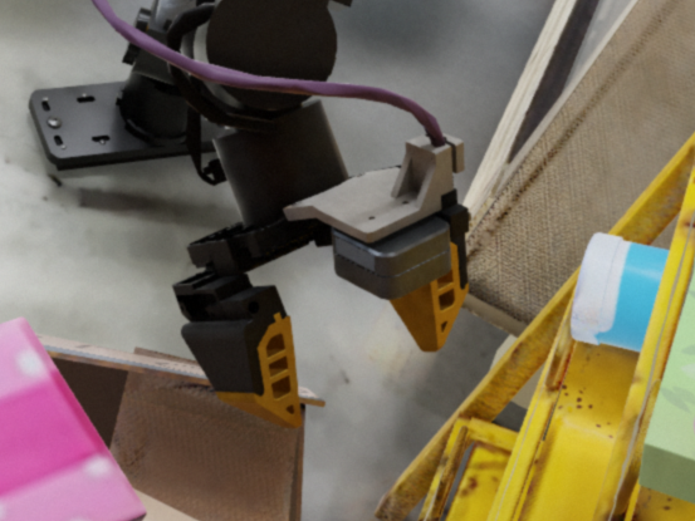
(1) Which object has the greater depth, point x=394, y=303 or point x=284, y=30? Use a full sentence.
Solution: Between point x=394, y=303 and point x=284, y=30, the one lying at greater depth is point x=394, y=303.
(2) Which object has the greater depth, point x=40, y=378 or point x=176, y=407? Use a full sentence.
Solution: Between point x=176, y=407 and point x=40, y=378, the one that lies farther from the camera is point x=176, y=407.
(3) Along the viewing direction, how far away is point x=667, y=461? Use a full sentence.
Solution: From the viewpoint of this photo, point x=667, y=461 is 0.564 m away.
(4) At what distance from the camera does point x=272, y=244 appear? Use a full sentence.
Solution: The camera is separated from point x=272, y=244 by 0.718 m.
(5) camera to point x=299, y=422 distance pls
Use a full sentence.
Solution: Point x=299, y=422 appears at a camera distance of 0.744 m.
